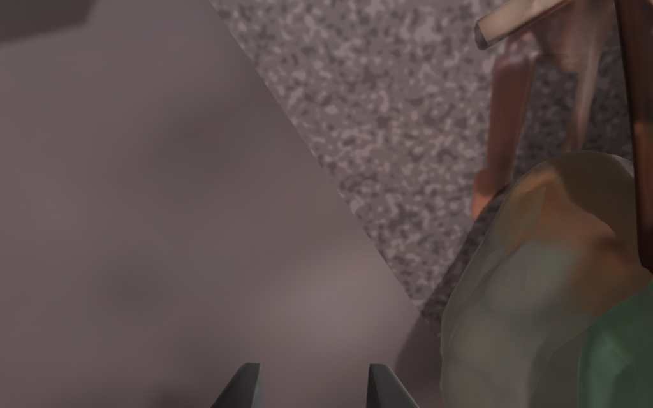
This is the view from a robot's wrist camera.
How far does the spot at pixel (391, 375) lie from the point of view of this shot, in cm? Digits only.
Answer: 10.0
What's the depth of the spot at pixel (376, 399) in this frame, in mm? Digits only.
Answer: 94
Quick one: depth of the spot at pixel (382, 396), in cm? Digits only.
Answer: 9.2
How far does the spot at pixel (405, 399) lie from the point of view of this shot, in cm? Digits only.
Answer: 9.1
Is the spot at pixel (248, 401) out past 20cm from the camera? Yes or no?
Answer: No.
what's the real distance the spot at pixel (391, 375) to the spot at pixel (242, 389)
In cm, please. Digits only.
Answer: 2.4
